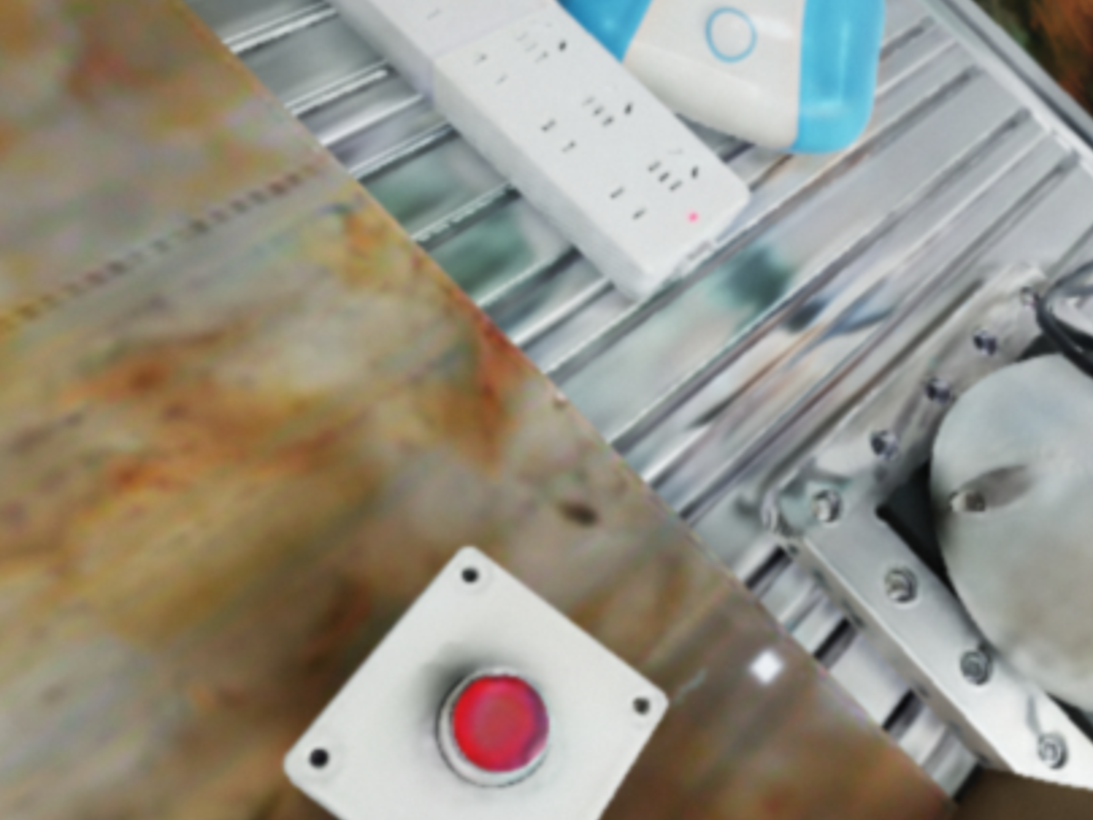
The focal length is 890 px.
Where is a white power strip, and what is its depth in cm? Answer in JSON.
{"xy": [450, 4], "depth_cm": 39.0}
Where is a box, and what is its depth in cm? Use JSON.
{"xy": [466, 748], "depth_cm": 21.4}
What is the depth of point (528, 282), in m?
0.398
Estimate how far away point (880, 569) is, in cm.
36.8
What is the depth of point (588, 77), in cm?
40.0
